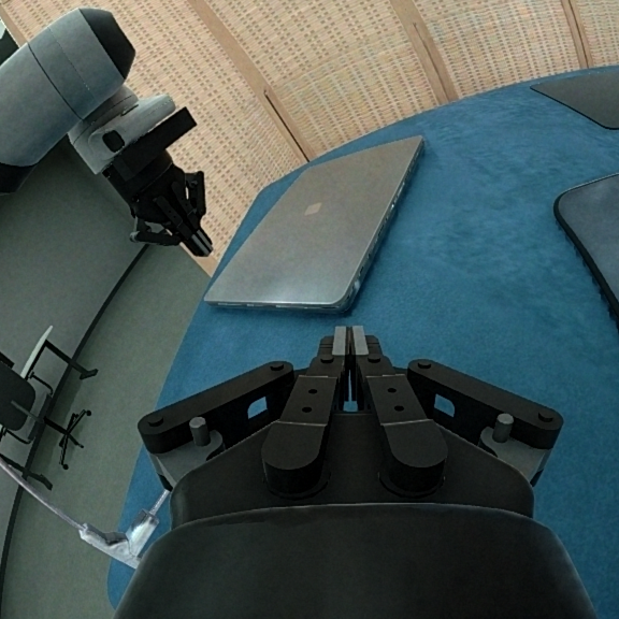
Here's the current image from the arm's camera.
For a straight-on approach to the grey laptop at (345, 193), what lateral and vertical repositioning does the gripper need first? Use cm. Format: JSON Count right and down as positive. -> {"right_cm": -0.1, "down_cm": -9.2}
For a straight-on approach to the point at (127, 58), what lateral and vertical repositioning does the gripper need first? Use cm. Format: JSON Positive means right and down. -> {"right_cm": -17.1, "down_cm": -20.9}
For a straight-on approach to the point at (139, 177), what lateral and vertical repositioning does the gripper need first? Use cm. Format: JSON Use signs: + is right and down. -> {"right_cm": -21.4, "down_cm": -11.8}
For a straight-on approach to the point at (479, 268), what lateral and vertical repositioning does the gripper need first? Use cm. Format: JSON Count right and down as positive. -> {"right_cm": 9.3, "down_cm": -3.4}
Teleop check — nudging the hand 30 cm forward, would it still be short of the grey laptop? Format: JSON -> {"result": false}
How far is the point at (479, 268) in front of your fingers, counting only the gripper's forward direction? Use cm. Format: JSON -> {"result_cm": 6.3}
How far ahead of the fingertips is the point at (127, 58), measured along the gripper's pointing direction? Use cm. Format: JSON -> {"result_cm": 5.3}
